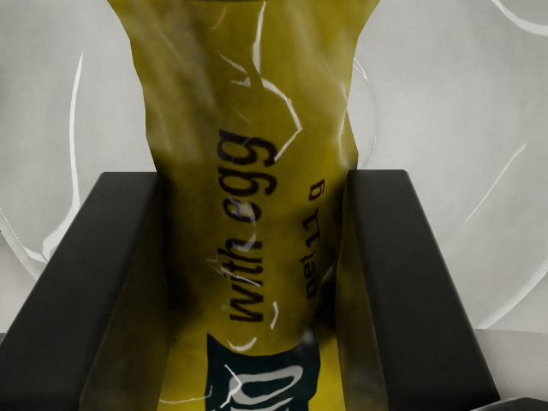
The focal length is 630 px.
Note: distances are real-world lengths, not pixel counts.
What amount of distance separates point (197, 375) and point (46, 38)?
7.4 cm

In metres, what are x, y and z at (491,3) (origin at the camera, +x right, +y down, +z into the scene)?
(0.040, -0.037, 0.116)

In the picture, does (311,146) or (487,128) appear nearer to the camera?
(311,146)

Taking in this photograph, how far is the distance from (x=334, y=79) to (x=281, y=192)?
0.040 ft

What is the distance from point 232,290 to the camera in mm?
67

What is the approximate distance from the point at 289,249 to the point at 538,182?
0.083 m

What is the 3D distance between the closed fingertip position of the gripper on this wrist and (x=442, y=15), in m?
0.068

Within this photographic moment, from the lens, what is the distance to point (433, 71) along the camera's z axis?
0.409 feet

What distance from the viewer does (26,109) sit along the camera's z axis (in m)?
0.121

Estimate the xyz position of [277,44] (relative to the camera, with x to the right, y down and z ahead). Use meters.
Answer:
(0.000, -0.014, 0.054)

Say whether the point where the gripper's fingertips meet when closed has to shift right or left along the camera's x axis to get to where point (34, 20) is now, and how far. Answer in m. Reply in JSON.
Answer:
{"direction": "left", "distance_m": 0.040}

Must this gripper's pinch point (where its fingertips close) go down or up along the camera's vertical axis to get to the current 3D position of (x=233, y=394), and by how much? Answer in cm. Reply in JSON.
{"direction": "down", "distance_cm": 1.7}

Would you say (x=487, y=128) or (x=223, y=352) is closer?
(x=223, y=352)

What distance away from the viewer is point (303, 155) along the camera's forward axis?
0.058m

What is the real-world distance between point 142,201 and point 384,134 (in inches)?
3.04

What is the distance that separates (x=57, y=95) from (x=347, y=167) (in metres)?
0.076

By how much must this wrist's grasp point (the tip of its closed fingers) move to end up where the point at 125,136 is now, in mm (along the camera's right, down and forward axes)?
(-28, -19, 53)

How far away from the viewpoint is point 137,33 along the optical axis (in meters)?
0.060

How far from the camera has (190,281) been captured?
0.069 meters

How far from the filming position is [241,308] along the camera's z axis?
0.221 ft

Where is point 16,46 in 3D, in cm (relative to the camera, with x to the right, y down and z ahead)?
(-4.6, -2.9, 11.4)

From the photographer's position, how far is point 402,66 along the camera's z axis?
0.408ft

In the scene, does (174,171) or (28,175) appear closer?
(174,171)

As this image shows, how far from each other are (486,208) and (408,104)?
29 mm

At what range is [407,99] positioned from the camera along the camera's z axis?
0.127 m
